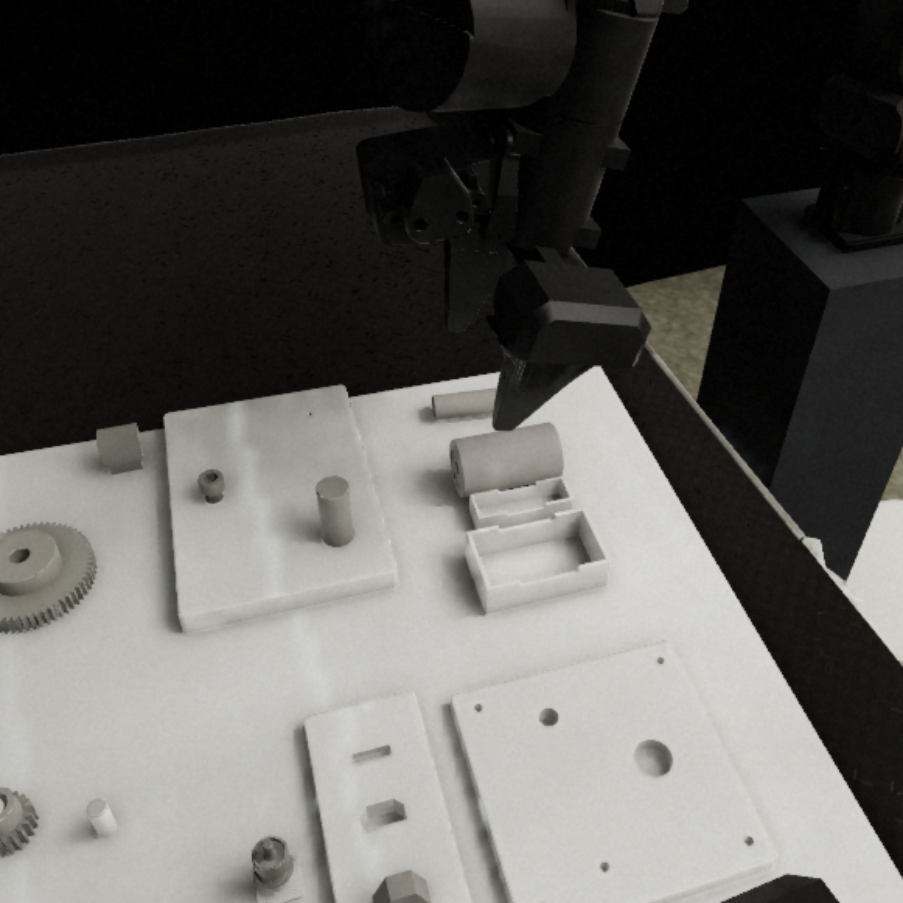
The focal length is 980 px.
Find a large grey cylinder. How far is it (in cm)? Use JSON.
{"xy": [502, 463], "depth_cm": 53.7}
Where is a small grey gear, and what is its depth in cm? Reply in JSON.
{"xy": [20, 824], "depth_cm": 39.2}
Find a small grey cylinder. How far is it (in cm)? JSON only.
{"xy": [470, 400], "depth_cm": 59.4}
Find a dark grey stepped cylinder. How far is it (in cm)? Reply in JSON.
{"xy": [268, 872], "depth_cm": 36.9}
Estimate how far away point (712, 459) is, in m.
0.60
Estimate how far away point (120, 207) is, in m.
0.78
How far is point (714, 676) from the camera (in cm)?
47.3
